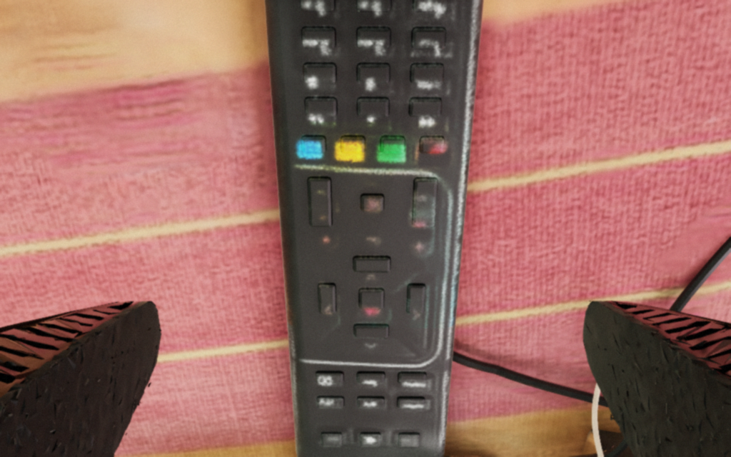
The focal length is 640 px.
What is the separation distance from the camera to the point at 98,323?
0.096 m

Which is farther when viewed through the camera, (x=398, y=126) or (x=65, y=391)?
(x=398, y=126)

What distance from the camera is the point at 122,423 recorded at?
0.331ft

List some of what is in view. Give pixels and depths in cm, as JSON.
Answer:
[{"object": "thin black cord", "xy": [712, 267], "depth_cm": 17.8}]

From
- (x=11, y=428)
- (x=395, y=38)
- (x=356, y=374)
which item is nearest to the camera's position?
(x=11, y=428)

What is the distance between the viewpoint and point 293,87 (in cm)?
14.6

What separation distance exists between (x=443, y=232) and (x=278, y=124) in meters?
0.049

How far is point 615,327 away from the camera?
0.339 ft

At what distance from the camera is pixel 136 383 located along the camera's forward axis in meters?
0.106

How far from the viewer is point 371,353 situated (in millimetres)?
184

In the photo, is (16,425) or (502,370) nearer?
(16,425)

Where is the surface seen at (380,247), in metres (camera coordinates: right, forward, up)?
(0.004, 0.167, -0.005)

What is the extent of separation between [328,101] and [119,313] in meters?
0.069

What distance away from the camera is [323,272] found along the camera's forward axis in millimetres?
170

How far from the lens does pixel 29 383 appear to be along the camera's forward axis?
0.246ft

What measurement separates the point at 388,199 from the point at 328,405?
7.0 cm

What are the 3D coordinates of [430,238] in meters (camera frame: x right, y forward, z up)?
(0.017, 0.165, -0.003)

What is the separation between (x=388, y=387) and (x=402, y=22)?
104 millimetres
